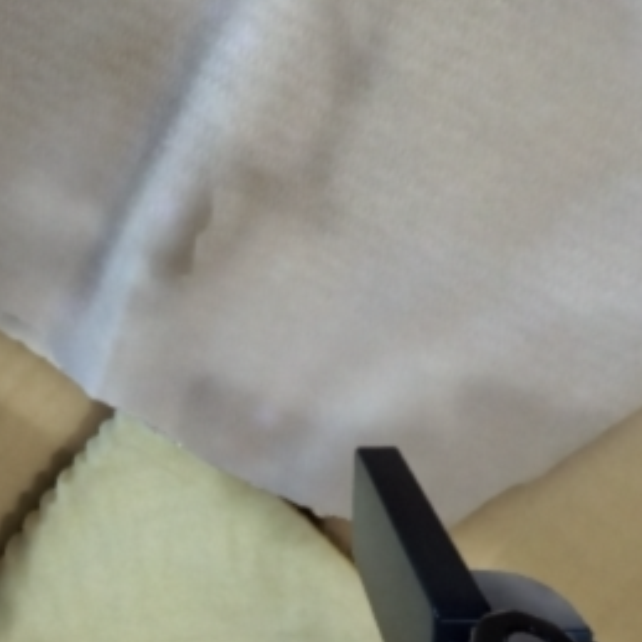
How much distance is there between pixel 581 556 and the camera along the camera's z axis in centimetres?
27.2

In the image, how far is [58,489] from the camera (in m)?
0.223

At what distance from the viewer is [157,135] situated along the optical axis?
18.3 centimetres

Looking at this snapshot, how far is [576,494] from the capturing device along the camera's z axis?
26.2cm

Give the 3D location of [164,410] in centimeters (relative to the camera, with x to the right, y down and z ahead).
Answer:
(-4.7, 2.4, 20.2)

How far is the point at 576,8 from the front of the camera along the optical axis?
0.188 m

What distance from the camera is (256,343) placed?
208 mm

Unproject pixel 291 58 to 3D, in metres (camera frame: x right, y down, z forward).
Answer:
(-0.008, -0.070, 0.172)

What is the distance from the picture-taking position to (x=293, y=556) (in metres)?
0.241

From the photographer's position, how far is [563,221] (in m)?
0.212

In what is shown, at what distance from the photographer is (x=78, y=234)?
0.193m

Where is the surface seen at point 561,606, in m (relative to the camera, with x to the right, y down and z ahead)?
(0.027, 0.032, 0.104)
